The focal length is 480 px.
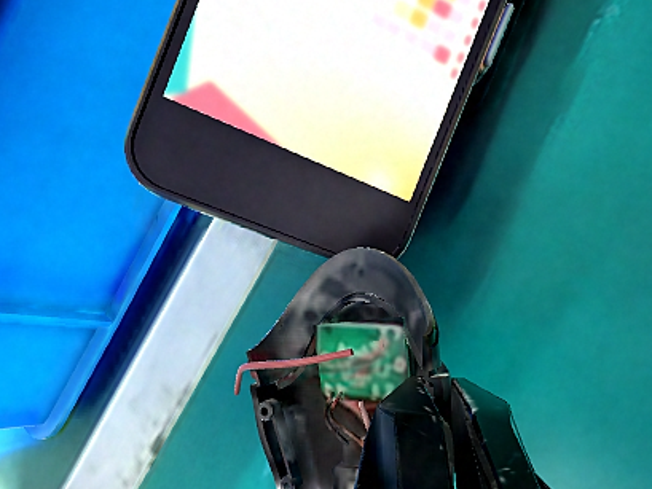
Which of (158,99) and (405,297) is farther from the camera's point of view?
(158,99)

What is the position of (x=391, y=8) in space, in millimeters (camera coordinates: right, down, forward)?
(19, -65, 138)

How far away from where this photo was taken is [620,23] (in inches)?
5.71

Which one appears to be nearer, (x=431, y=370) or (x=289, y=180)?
(x=431, y=370)

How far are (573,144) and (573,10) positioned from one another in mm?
46

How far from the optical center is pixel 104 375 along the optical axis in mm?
243

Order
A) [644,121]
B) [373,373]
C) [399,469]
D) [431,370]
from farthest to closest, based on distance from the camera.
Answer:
[644,121], [373,373], [431,370], [399,469]

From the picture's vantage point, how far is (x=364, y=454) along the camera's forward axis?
0.226ft

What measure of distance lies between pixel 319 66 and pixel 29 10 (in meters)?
0.092

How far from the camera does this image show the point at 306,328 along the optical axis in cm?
12.6

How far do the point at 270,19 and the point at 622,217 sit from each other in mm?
113

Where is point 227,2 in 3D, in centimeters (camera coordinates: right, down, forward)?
(-2.5, -6.2, 13.5)

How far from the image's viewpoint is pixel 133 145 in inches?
5.32

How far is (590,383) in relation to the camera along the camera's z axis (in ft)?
0.418

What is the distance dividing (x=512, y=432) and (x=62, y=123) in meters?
0.178

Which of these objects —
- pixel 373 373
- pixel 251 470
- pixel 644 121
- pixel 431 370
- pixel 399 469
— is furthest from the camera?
pixel 251 470

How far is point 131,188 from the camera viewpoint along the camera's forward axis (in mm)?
209

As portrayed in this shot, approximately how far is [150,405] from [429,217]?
14.4 cm

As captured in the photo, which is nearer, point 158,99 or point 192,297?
point 158,99

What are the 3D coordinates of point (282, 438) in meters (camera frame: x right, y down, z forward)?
(-0.010, 0.048, 0.118)

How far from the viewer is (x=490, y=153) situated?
0.159 m

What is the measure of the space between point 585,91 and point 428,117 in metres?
0.053

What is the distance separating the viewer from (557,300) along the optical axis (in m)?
0.137
